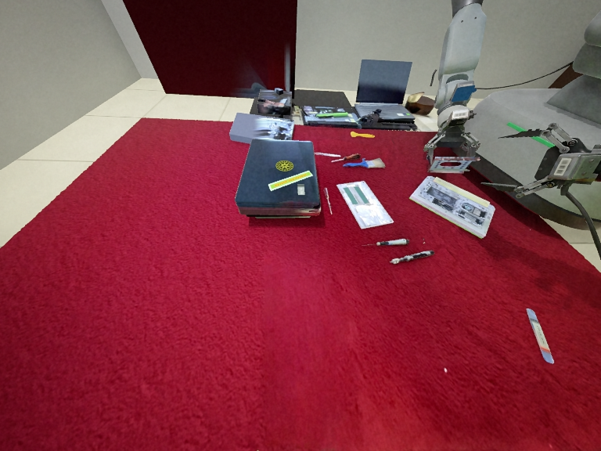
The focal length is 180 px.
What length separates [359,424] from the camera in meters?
0.320

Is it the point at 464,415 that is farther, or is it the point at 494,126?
the point at 494,126

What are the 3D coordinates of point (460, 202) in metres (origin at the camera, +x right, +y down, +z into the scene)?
(0.597, -0.086, 0.663)

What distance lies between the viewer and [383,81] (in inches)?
43.43

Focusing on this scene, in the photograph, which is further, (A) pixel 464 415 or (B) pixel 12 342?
(B) pixel 12 342

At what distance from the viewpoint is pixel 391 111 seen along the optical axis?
1.088 m

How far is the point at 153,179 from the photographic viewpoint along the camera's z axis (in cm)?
66.0

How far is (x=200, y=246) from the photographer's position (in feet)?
1.675

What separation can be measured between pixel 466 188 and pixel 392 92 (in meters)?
0.795

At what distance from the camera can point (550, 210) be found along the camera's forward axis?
0.560 metres

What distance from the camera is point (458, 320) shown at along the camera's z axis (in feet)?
1.427

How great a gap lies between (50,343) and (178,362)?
0.265 metres

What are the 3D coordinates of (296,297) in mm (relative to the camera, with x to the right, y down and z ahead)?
(-11, 179, 444)

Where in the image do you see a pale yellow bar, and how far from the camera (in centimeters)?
(481, 201), 66.0 centimeters

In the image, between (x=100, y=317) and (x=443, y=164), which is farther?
(x=443, y=164)

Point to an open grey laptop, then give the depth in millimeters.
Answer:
(378, 80), 1101 millimeters

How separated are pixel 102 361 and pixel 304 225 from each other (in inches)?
21.08

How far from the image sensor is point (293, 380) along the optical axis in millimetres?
351

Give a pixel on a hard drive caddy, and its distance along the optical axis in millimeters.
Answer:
[437, 162], 547 millimeters

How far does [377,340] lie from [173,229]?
62.7 centimetres
